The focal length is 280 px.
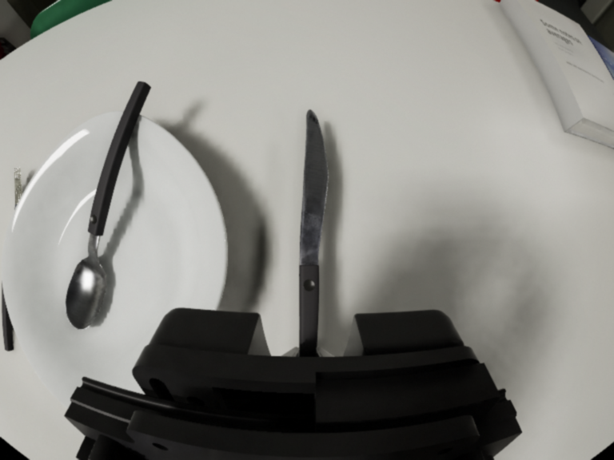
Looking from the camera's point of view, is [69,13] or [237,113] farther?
[69,13]

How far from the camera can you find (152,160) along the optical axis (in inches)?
6.83

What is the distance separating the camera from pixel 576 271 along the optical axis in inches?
7.29

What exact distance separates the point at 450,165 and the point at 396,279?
0.103 meters

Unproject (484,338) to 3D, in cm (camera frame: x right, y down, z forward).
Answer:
(13.5, 8.2, 17.6)

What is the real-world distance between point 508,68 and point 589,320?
0.947ft

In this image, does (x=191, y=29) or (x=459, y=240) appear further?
(x=191, y=29)

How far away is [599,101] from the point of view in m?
0.191

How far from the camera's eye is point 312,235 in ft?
0.543

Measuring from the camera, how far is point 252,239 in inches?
7.53

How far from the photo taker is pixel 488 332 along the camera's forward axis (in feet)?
0.580

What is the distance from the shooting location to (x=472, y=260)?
188 millimetres

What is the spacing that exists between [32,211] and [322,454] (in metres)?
0.279

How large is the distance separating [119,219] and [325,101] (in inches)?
7.48

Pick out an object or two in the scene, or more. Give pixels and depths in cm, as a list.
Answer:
- knife (312, 198): 17.1 cm
- black handled spoon (93, 295): 17.4 cm
- white book (590, 88): 19.4 cm

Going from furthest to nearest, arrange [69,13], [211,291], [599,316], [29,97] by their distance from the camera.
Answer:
[69,13]
[29,97]
[599,316]
[211,291]

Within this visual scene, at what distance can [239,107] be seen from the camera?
21.4 cm

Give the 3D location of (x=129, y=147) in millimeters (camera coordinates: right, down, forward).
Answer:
(-131, -61, 177)
